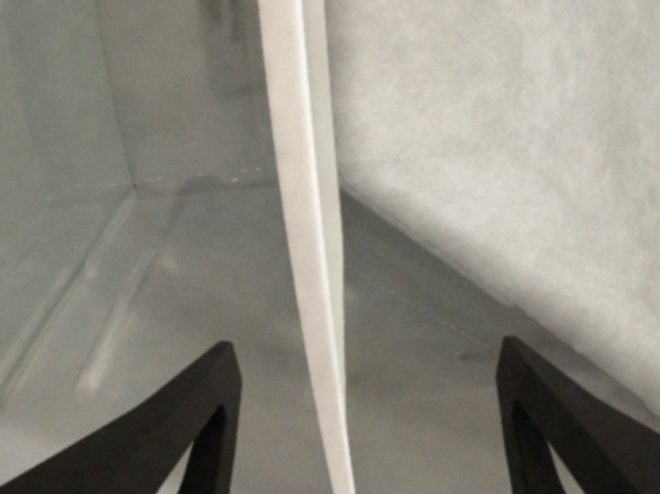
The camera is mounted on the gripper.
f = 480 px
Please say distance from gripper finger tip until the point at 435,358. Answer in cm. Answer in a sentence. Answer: The point at 435,358 is located 18.8 centimetres from the end effector's fingertips.
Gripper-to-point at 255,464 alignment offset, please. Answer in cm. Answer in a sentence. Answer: The alignment correction needed for the point at 255,464 in the gripper's frame is 5.7 centimetres left and 13.5 centimetres down.
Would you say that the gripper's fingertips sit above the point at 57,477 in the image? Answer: Yes.
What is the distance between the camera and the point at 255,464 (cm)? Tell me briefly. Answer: The point at 255,464 is at a depth of 22.5 centimetres.
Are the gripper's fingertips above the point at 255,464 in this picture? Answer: Yes.
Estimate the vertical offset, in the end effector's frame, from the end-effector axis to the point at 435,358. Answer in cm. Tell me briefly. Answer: You'd move 12.9 centimetres down.
